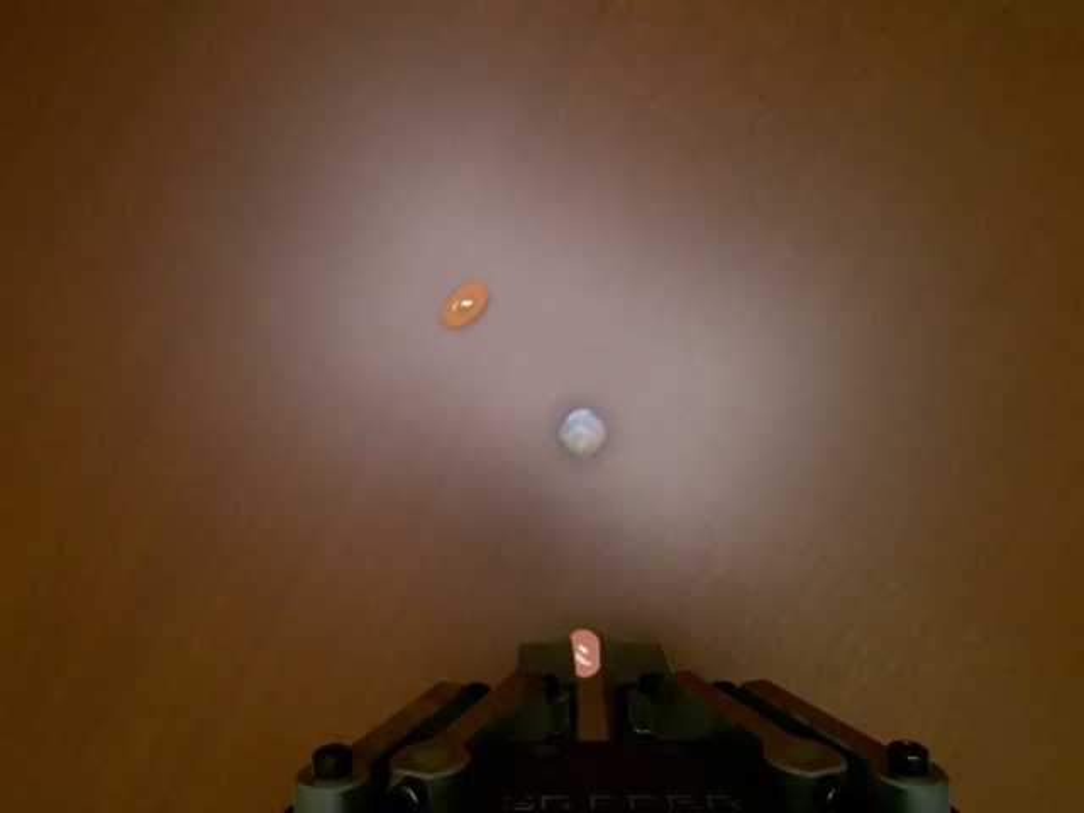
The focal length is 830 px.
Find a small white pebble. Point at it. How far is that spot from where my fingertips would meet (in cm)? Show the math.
Where the fingertips would meet: at (583, 639), depth: about 22.7 cm
Small white pebble: at (583, 424), depth: about 27.7 cm
Forward = object depth - fingertip depth = 27.7 - 22.7 = 5.0 cm
Right of the fingertips: about 0.3 cm
Down from the fingertips: about -5.8 cm
Total distance = sqrt(forward^2 + right^2 + down^2) = sqrt(5.0^2 + 0.3^2 + (-5.8)^2) = 7.7 cm
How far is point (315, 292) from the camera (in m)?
0.29
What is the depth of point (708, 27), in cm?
29.0
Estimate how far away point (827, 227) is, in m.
0.29
